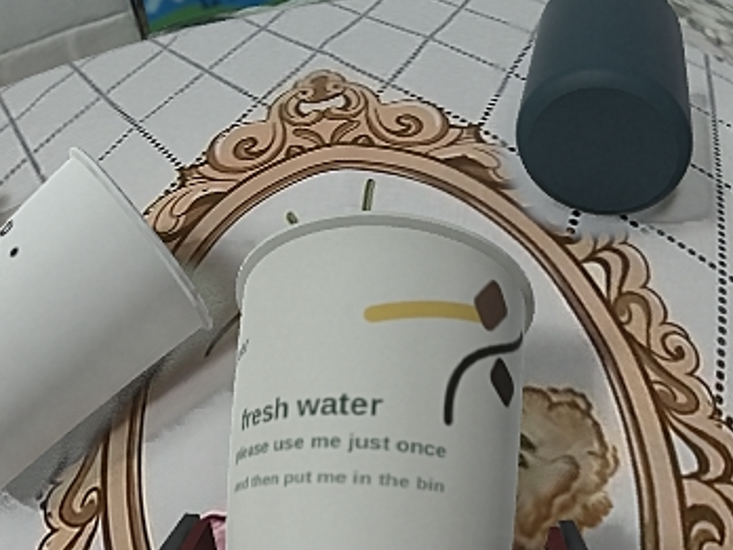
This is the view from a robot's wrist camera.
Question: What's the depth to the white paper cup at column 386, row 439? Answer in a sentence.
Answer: In this image, the depth of the white paper cup at column 386, row 439 is roughly 9.0 centimetres.

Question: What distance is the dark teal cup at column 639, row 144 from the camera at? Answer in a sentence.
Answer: From the viewpoint of this photo, the dark teal cup at column 639, row 144 is 17.7 centimetres away.

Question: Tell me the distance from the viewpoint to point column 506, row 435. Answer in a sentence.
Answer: The camera is separated from point column 506, row 435 by 10.2 centimetres.

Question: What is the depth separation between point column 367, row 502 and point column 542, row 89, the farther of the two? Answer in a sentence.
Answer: Point column 542, row 89 is farther from the camera than point column 367, row 502 by 9.6 centimetres.

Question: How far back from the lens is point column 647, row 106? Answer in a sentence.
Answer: In this image, the depth of point column 647, row 106 is roughly 16.6 centimetres.

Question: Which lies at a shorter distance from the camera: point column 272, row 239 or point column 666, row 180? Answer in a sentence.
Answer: Comparing point column 272, row 239 and point column 666, row 180, the smaller distance from the camera belongs to point column 272, row 239.

